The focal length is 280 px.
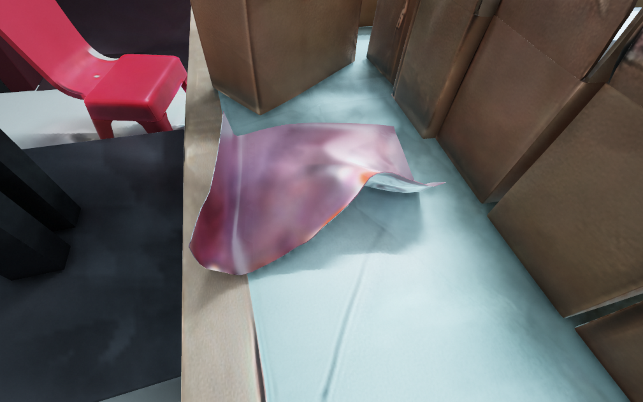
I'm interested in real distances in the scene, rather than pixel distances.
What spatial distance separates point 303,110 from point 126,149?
0.572 metres

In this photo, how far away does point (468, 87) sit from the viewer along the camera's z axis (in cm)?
29.4

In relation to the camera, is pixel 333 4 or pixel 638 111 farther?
pixel 333 4

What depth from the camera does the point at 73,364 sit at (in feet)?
1.395

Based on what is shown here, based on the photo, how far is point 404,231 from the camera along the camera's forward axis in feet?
0.892

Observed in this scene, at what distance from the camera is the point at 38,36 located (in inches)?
29.79

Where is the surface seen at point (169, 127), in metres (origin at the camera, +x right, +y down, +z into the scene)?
(-0.473, -0.229, 0.878)

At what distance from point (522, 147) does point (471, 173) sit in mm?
66

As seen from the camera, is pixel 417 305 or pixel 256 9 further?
pixel 256 9

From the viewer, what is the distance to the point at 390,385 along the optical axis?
193mm

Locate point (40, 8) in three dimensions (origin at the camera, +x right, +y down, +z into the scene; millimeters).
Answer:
(-763, -522, 769)

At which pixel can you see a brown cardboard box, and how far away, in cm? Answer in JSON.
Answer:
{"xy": [442, 21], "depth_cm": 29.4}

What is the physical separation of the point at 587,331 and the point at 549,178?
119 millimetres

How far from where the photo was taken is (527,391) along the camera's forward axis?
0.195 meters

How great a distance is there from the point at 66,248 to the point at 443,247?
0.652 meters

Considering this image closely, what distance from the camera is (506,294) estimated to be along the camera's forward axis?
0.780 feet

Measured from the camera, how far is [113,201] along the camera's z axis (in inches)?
24.18

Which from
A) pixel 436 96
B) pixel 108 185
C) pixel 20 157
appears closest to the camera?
pixel 436 96
